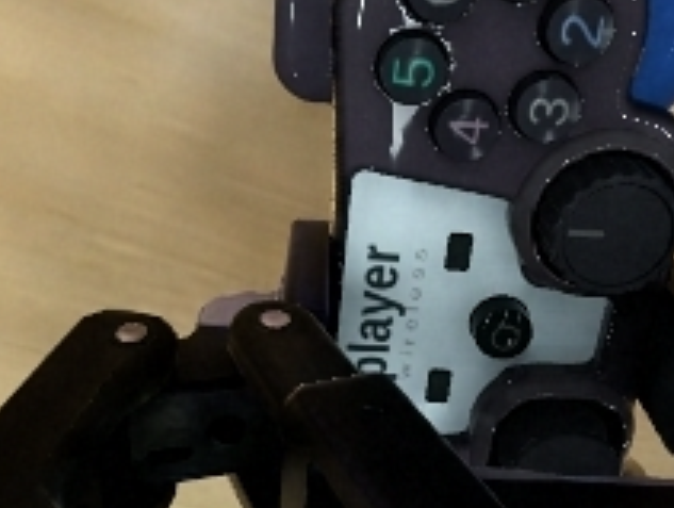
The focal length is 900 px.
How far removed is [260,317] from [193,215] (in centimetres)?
11.2

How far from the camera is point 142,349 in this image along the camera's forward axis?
0.365 ft

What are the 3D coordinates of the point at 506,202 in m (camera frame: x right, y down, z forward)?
(0.027, -0.008, 0.144)

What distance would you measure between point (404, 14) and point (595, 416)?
0.077 metres

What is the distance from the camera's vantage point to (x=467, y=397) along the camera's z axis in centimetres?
16.0

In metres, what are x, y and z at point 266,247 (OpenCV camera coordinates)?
(-0.018, -0.002, 0.235)

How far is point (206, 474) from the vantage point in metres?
0.121

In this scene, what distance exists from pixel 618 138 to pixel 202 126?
11.2cm

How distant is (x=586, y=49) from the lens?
0.419 ft

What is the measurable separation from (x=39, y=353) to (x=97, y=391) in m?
0.149

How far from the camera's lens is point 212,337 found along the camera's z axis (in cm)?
12.6

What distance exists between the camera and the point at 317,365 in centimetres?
11.1

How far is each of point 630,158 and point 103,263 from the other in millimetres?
141

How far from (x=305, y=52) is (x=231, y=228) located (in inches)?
4.01

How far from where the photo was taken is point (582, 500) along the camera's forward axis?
0.316ft

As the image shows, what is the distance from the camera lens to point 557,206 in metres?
0.134

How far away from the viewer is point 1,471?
8.8cm

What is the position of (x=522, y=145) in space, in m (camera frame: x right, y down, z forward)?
(0.028, -0.016, 0.137)
